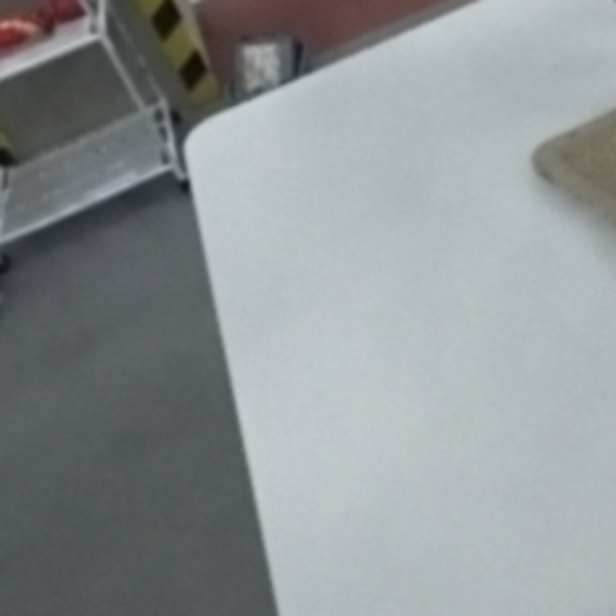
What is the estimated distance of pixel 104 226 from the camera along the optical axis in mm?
2161

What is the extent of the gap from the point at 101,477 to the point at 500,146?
4.003 ft

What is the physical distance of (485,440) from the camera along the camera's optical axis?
43.7 centimetres

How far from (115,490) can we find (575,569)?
129.1 centimetres

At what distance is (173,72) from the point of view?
7.635 feet

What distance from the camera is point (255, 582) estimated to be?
1336 millimetres

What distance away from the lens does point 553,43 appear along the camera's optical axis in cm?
64.9

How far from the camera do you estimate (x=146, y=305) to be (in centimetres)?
187.8

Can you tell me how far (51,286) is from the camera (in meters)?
2.060

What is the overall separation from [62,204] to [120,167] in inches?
7.01

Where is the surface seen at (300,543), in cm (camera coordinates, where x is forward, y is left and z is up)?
(44.2, 0.2, -12.1)

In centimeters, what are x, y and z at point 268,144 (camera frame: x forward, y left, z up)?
(70.1, 3.6, 15.2)

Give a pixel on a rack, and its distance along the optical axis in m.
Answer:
(109, 154), 2.237 m

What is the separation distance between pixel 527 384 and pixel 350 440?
10.8 cm

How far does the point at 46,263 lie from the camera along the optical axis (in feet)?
7.020
